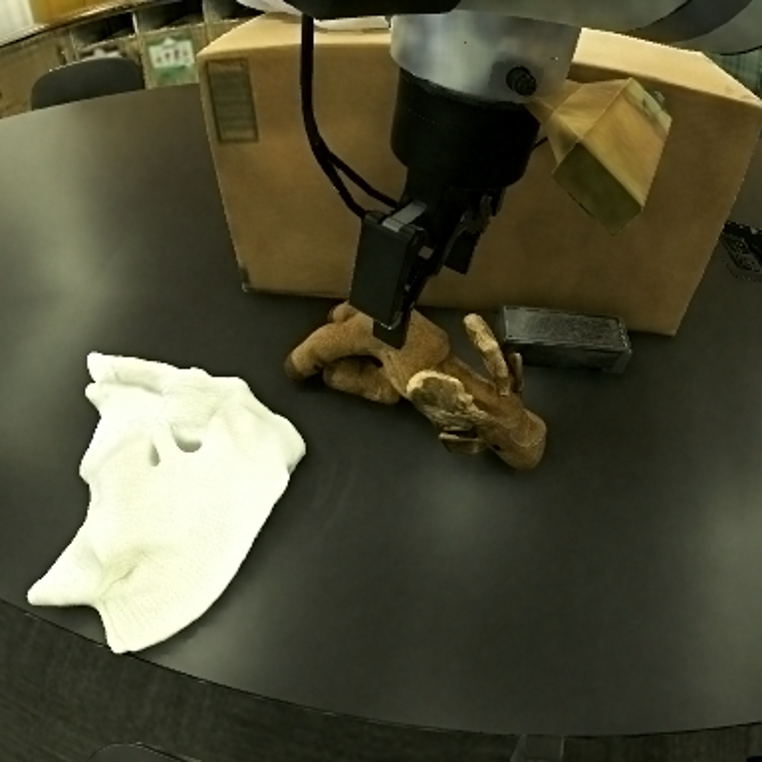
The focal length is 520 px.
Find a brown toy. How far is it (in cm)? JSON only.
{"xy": [443, 389], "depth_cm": 35.2}
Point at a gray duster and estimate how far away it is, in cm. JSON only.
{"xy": [534, 332], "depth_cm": 45.2}
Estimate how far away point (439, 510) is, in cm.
37.3
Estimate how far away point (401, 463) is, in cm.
40.1
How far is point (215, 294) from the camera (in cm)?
54.3
